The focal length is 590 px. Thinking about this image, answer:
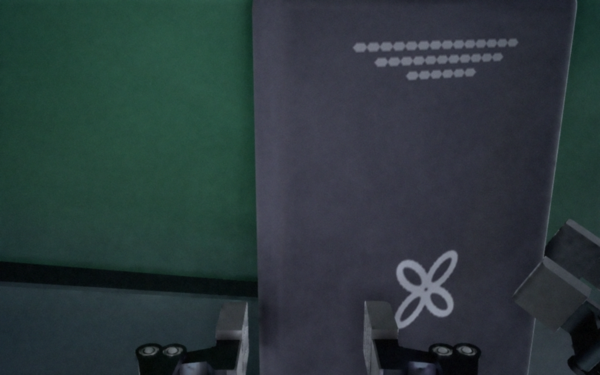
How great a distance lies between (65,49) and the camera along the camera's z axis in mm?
154

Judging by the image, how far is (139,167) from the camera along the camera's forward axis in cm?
18.3

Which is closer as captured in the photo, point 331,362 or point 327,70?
point 327,70

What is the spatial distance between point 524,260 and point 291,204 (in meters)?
0.107

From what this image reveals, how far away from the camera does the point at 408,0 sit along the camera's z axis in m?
0.176

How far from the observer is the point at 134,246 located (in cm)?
19.9

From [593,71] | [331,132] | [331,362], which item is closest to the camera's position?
[331,132]

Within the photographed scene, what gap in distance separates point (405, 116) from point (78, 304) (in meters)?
0.121

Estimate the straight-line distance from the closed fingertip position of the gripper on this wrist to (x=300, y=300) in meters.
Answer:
0.010

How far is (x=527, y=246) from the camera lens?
228mm

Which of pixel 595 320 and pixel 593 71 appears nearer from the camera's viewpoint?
pixel 595 320

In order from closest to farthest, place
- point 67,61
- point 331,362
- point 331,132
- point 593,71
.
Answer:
point 67,61 < point 331,132 < point 331,362 < point 593,71

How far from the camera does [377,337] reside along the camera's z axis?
0.171m

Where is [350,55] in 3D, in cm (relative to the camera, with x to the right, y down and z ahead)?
(1.5, -3.8, 17.3)

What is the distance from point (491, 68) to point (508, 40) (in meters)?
0.011

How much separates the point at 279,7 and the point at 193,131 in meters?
0.048

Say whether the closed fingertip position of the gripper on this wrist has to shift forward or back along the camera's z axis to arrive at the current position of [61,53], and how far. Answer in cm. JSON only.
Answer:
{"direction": "back", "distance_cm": 3.2}

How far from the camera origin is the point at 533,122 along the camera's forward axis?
212mm

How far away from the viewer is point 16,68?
151mm

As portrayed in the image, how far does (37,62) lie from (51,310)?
0.080 meters

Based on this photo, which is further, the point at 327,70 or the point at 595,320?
the point at 595,320

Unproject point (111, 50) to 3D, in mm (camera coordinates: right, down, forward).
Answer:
(-51, -37, 159)

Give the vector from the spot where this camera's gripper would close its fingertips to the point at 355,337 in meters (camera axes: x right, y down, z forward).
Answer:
(0.017, 0.005, 0.016)

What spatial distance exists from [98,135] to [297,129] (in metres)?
0.058

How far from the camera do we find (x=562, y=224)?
307 millimetres

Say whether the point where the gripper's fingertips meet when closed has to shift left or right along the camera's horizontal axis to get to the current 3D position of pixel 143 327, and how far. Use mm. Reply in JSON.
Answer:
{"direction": "left", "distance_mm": 57}

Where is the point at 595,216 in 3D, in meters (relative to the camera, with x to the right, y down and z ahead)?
(0.159, 0.016, 0.317)
